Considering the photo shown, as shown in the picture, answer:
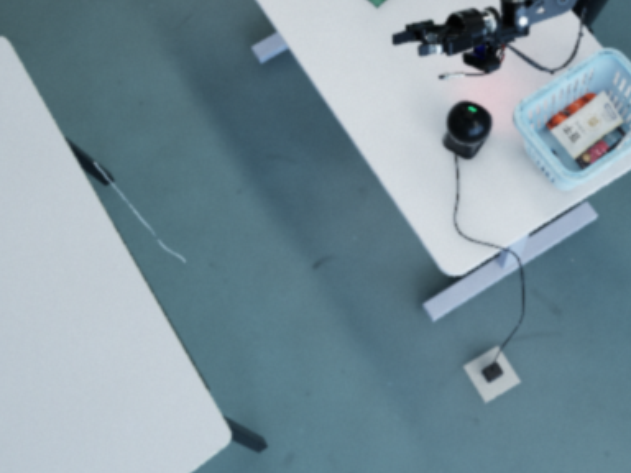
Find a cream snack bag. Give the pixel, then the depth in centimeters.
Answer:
(582, 125), 198.6 centimeters

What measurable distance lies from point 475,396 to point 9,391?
1.274 metres

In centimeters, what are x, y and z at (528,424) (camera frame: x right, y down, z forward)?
(59.4, 52.4, 258.9)

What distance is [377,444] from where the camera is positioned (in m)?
2.615

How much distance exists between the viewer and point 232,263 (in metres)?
2.818

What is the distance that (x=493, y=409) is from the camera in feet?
8.565

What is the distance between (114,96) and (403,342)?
4.050 ft

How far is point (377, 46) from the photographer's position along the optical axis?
84.77 inches

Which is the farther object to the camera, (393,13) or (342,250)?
(342,250)

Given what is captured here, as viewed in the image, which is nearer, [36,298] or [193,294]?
[36,298]

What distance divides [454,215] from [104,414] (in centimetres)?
84.2

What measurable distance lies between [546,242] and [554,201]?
71.1 cm

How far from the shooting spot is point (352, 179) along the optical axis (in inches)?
112.67

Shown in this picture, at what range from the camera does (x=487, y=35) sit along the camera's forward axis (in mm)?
1744

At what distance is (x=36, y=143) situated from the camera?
2158mm

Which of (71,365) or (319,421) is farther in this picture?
(319,421)

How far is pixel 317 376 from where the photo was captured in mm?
2689

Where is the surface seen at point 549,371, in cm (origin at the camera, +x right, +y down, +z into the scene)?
(66.5, 38.4, 262.6)
